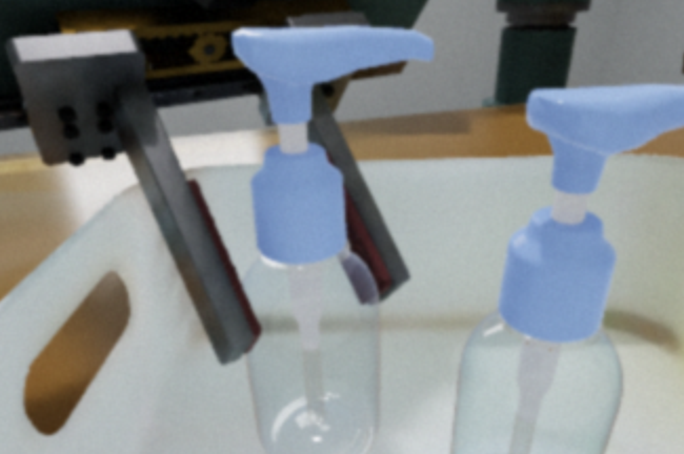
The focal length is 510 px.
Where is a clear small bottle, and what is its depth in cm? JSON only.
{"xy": [325, 328], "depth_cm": 11.1}
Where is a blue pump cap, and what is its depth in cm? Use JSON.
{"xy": [556, 270], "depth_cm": 9.2}
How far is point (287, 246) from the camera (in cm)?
10.8
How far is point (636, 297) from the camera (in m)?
0.200
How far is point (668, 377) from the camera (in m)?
0.179
